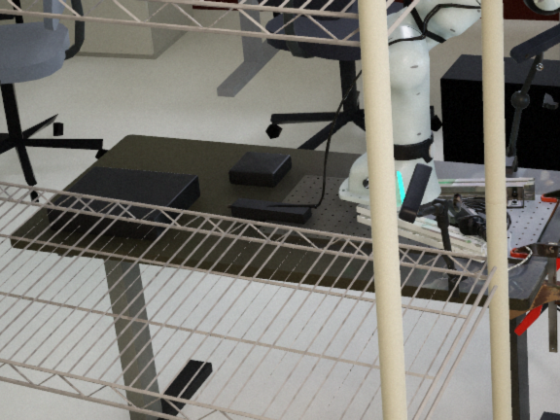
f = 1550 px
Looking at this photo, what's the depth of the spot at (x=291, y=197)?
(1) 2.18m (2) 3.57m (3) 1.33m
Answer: 2
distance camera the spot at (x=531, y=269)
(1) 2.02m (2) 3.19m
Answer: 2
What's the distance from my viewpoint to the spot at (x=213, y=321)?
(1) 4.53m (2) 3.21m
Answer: 1
